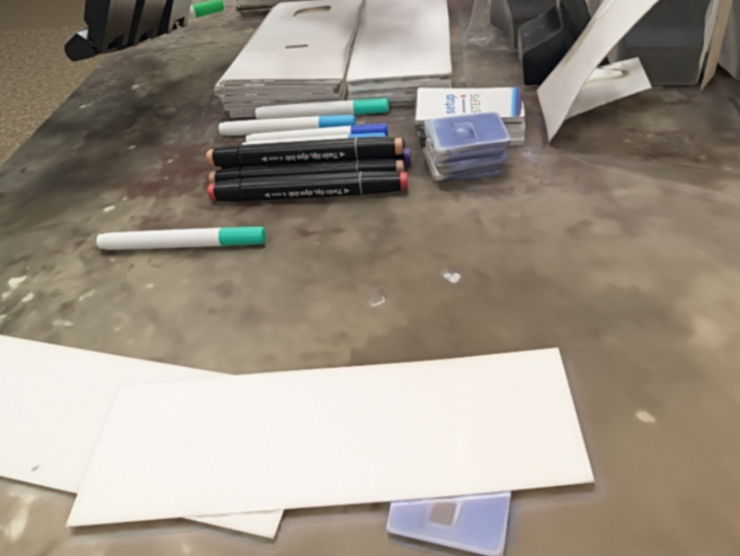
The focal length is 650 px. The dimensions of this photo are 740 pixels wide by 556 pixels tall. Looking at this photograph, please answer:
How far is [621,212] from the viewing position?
0.457 meters

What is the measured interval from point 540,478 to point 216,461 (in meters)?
0.162

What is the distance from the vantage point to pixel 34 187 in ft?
1.885

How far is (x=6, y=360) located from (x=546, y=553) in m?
0.336

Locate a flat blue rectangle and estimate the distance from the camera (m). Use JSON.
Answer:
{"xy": [457, 522], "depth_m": 0.294}

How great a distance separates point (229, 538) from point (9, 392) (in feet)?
0.579

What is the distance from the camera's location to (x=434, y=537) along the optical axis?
29.0 cm

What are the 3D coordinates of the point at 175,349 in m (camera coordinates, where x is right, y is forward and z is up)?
(-0.119, 0.404, -0.044)

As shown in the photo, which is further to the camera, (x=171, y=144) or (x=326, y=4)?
(x=326, y=4)

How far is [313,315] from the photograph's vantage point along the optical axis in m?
0.412

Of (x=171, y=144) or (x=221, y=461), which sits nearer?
(x=221, y=461)

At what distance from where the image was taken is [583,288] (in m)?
0.403

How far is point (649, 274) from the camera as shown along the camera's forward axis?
0.406 m

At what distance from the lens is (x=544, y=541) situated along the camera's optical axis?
0.936ft

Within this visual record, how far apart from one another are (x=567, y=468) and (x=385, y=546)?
3.68 inches

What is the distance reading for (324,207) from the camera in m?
0.502

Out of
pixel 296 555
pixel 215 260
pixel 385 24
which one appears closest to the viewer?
pixel 296 555

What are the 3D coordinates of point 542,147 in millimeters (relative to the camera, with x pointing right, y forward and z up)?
(143, 535, 108)
